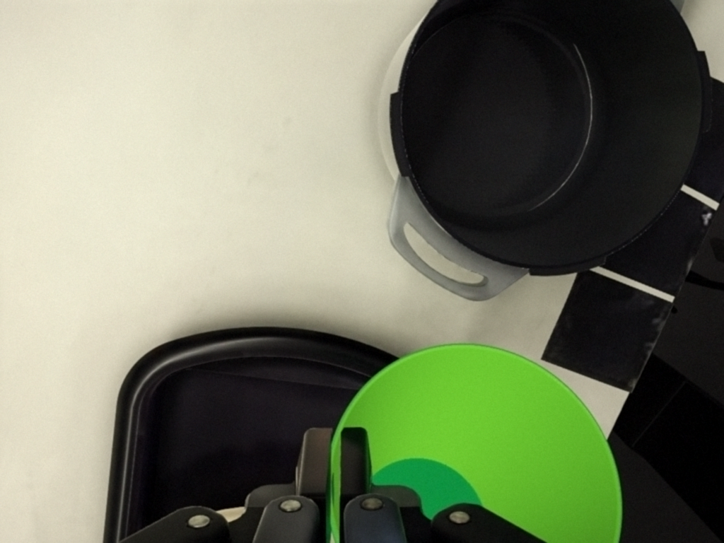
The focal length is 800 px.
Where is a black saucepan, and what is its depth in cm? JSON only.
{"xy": [573, 139], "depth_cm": 37.2}
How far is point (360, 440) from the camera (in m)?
0.20
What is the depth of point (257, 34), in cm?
35.5
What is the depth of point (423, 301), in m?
0.38
